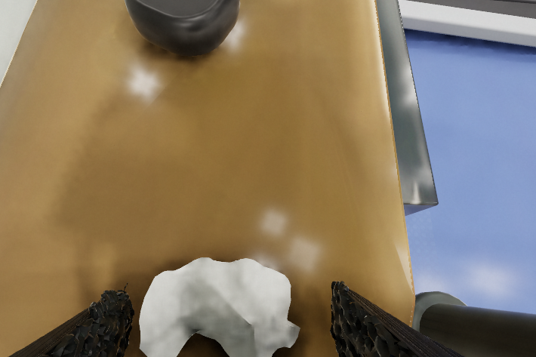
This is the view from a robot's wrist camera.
Question: Along the approach direction, how far must the gripper still advance to reach the small black case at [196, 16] (cm)?
Answer: About 7 cm.

Question: Along the approach direction, how far must the gripper still advance to reach the surface at [38, 156] (cm)?
Answer: About 5 cm.

Question: Along the approach direction, how far must the gripper still advance to reach the surface at [119, 64] (cm)?
Answer: About 9 cm.

Question: How far do I shift left or right to line up with the surface at [119, 64] (cm)?
Answer: Left: 6 cm.

Question: wrist cam: the small black case above or below the jaws' center line, how far
[cm]
Answer: Up: 10 cm.

Question: left or right of the jaws: the small black case
Answer: Left.

Question: sideways + vertical offset from gripper axis to the surface at [38, 156]
[cm]
Answer: Left: 9 cm; up: 4 cm.

